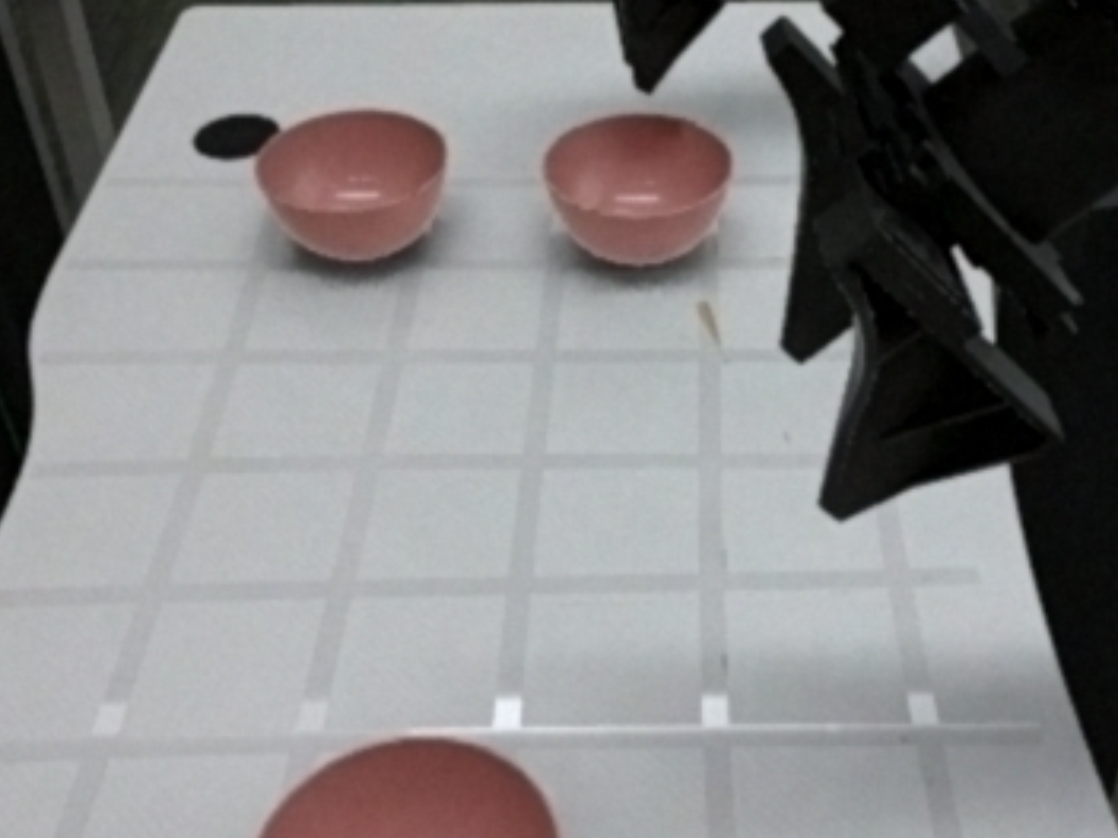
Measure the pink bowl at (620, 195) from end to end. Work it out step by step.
Physical span ≈ 10.8 cm
Edges: (547, 188), (730, 188)
Span in pixels = 730 − 547 = 183 px
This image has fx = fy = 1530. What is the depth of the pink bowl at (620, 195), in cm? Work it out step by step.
Depth = focal length × physical span ÷ span in pixels = 1530 × 10.8 ÷ 183 = 90.3 cm
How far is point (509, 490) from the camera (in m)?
0.800
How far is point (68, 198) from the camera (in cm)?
225.1
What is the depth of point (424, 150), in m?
0.974
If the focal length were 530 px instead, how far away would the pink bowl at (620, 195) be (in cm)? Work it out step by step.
Depth = focal length × physical span ÷ span in pixels = 530 × 10.8 ÷ 183 = 31.3 cm
